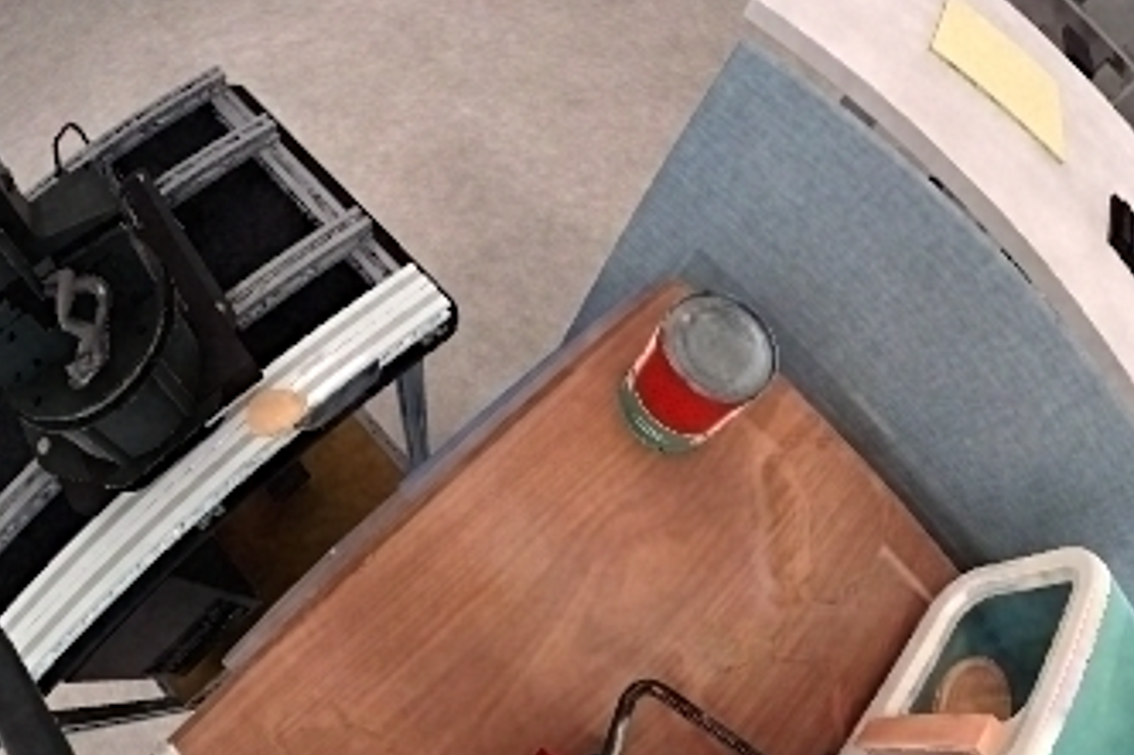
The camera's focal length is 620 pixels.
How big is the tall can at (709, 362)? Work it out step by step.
Physical size ≈ 9.8 cm
Endpoints: (653, 447), (748, 304)
Size in the image = √((748 - 653)² + (447 - 304)²) = 172 px
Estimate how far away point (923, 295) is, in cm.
34.3
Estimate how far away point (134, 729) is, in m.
0.76
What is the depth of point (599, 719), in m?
0.31
